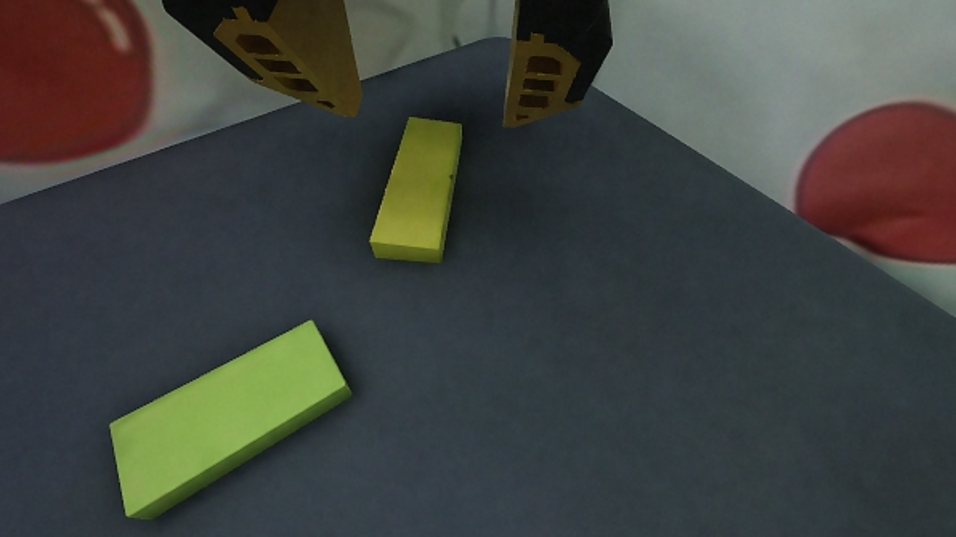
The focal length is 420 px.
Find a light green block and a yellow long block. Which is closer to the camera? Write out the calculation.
Light green block: pixel (149, 468), depth ≈ 12.2 cm
Yellow long block: pixel (396, 234), depth ≈ 18.5 cm
Compare the depths: 12.2 < 18.5
Answer: light green block
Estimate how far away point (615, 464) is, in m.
0.15
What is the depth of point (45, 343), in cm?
15.4
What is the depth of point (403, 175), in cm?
20.9
